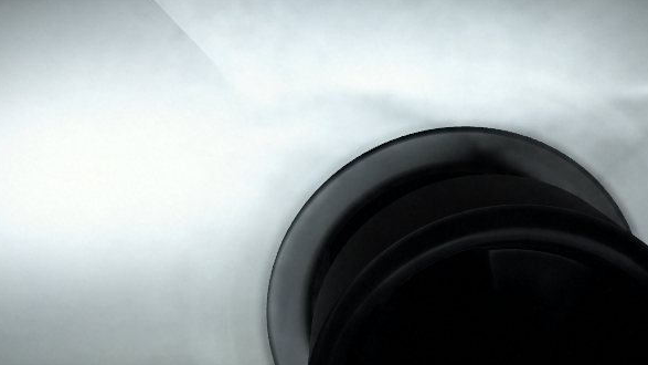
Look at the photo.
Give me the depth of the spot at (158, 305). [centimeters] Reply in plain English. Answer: Relative to the camera, the spot at (158, 305) sits at a depth of 21.0 cm.
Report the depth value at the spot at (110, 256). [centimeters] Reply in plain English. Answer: By my estimate, the spot at (110, 256) is 20.6 cm from the camera.
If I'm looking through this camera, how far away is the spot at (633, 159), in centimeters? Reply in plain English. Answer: Seen from the camera, the spot at (633, 159) lies at a depth of 20.2 cm.
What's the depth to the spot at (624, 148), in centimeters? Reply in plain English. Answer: The spot at (624, 148) is at a depth of 20.1 cm.
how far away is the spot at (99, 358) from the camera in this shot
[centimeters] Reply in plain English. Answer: The depth of the spot at (99, 358) is 21.3 cm.
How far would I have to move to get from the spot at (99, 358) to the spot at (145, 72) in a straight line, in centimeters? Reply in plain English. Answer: Between the spot at (99, 358) and the spot at (145, 72), the distance is 8.6 cm.
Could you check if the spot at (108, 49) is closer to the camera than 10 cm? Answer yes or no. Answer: no
